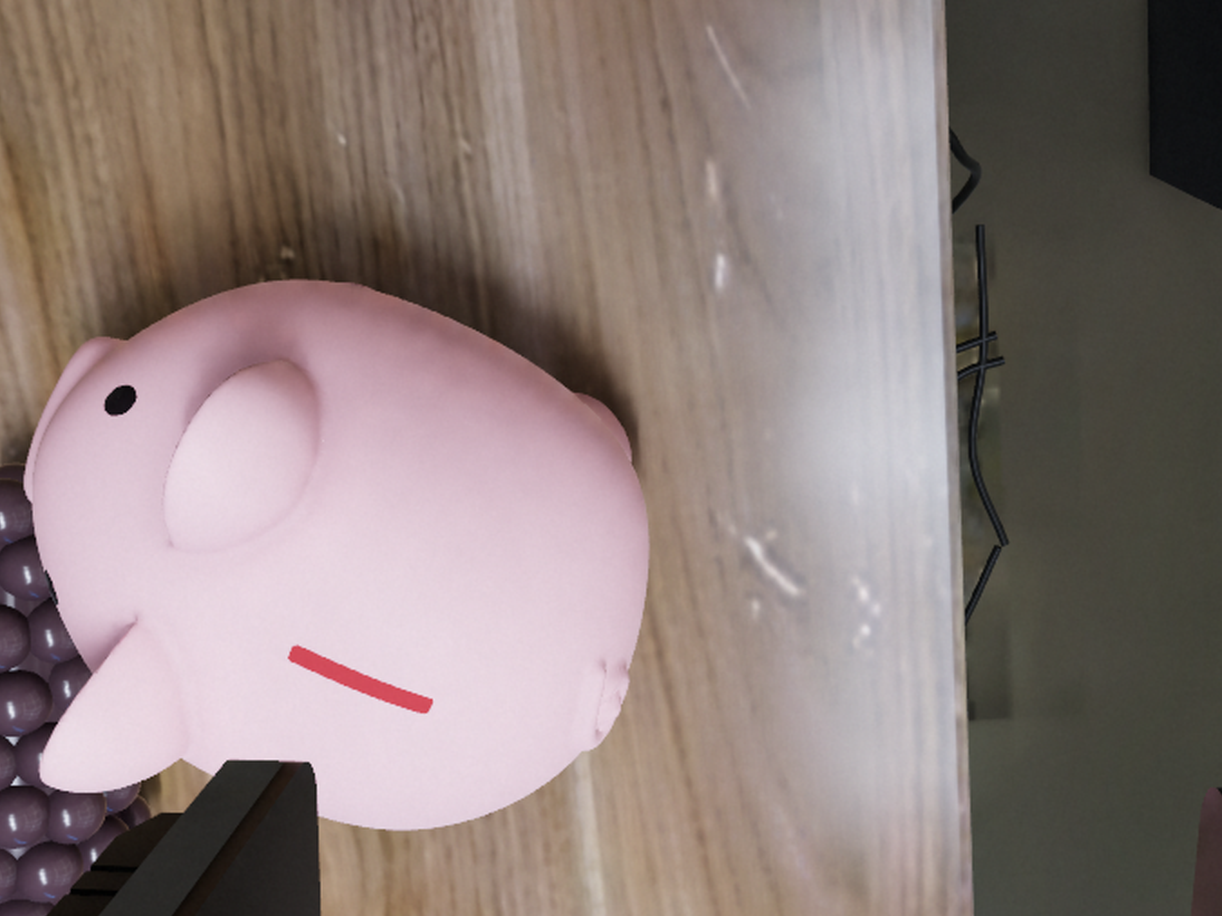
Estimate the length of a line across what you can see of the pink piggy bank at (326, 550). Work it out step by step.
Actual size ≈ 13.4 cm
Edge pixels: (32, 515), (646, 589)
Size in the image = √((646 - 32)² + (589 - 515)²) = 618 px
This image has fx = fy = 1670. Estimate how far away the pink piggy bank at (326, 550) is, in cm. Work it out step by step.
Depth = focal length × actual size / size in the image = 1670 × 13.4 / 618 = 36.2 cm
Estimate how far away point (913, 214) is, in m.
0.437
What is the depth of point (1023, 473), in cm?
136.0
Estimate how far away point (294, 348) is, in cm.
36.1
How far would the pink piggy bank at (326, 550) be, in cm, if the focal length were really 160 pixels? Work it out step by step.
Depth = focal length × actual size / size in the image = 160 × 13.4 / 618 = 3.5 cm
